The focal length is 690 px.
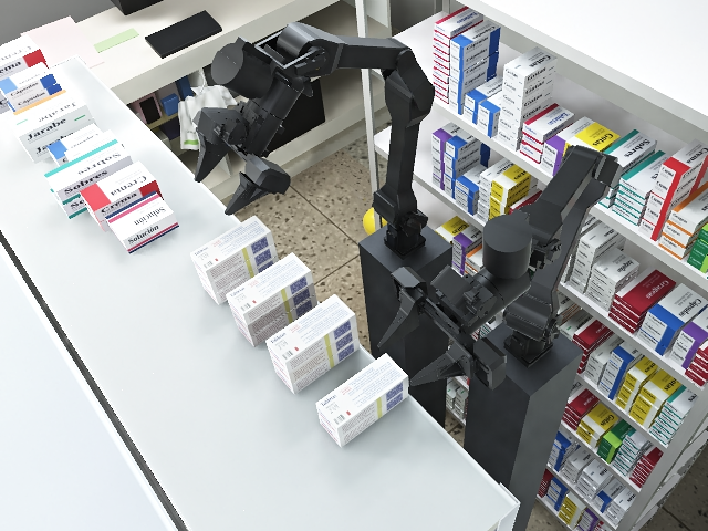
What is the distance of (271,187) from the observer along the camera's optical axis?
3.119 ft

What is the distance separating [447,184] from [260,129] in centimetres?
106.3

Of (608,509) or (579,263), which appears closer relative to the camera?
(579,263)

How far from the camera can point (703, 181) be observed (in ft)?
4.980

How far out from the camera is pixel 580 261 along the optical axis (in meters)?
1.672

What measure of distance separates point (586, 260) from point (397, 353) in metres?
0.505

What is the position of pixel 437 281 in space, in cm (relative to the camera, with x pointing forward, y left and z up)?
(80.9, -9.8, -1.9)

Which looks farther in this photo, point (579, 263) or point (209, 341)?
point (579, 263)

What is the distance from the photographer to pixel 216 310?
0.979 m

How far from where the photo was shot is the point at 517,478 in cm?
150.8

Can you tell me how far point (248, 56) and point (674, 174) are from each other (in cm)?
84.6

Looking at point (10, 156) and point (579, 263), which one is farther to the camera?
point (579, 263)

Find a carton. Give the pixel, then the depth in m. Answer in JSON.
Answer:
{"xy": [375, 384], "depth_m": 0.823}

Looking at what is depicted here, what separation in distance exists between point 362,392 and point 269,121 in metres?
0.404

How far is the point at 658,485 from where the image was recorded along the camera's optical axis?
6.193 feet

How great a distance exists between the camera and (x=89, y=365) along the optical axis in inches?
36.87

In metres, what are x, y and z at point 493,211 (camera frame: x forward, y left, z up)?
(1.842, -0.375, 0.144)

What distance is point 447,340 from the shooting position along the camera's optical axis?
66.56 inches
